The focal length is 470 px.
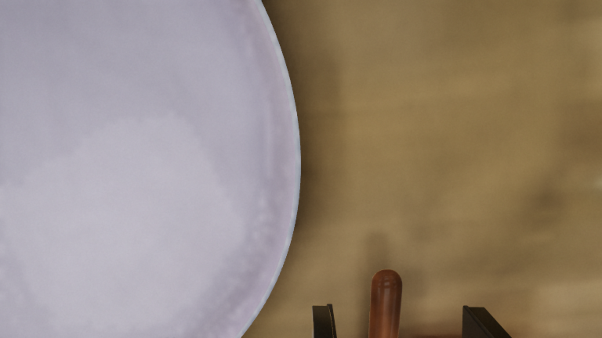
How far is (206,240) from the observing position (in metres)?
0.193

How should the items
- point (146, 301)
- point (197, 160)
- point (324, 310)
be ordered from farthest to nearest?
point (146, 301), point (197, 160), point (324, 310)

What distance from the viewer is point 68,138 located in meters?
0.179

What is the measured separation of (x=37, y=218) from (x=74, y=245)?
0.058ft

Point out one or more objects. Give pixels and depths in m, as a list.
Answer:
- brown wooden spoon (385, 288): 0.180 m

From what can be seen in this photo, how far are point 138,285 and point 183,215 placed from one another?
3.9cm

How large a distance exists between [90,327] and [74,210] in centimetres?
5.7

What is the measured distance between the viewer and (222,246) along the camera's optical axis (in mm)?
194

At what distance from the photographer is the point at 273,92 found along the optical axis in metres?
0.170

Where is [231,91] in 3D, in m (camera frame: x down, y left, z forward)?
(-0.029, 0.025, 0.172)

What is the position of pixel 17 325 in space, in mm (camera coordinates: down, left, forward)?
(69, 125, 207)

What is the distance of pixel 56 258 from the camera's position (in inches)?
7.72

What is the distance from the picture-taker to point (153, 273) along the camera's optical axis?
19.8cm

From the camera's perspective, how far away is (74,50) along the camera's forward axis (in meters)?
0.168

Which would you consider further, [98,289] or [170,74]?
[98,289]

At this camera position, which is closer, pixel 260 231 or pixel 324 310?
pixel 324 310

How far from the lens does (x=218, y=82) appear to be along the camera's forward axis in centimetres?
17.1

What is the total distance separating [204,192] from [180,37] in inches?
2.35
